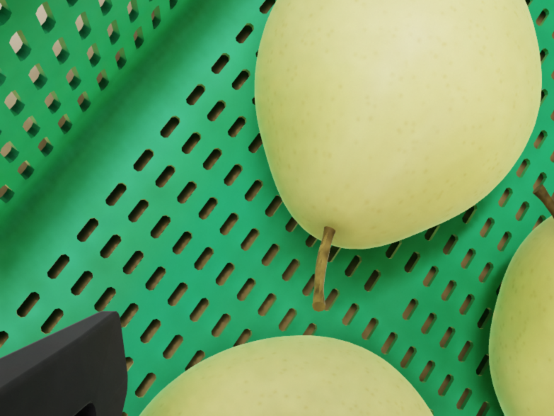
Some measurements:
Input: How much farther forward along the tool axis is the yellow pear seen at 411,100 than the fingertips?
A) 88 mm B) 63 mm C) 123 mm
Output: B
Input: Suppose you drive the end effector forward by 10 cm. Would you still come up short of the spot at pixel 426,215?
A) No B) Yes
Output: A
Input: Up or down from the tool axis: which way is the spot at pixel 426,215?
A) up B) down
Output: B
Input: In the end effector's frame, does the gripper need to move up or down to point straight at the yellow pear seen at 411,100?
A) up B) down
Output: A
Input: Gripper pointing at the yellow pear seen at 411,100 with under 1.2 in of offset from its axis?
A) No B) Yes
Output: B
